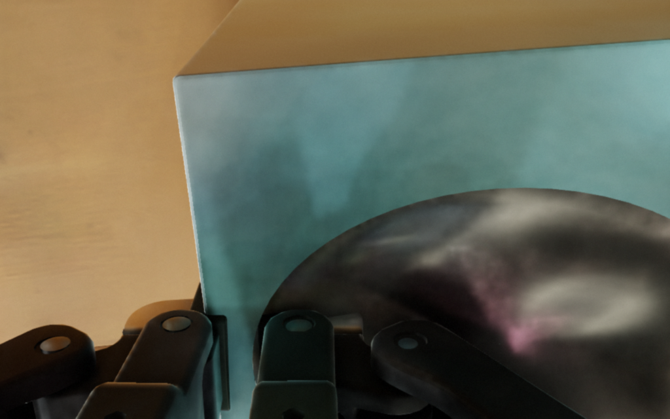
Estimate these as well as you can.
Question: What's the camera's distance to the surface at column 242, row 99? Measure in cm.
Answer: approximately 12.5 centimetres

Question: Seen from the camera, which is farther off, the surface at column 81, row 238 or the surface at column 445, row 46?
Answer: the surface at column 81, row 238

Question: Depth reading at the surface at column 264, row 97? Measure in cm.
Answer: approximately 12.5 centimetres

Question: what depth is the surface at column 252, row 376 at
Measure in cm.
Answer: approximately 14.4 centimetres

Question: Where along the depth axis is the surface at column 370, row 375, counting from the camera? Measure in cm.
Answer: approximately 12.7 centimetres

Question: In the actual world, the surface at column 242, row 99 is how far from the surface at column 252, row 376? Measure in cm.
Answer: approximately 5.2 centimetres

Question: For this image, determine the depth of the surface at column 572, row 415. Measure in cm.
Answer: approximately 10.9 centimetres

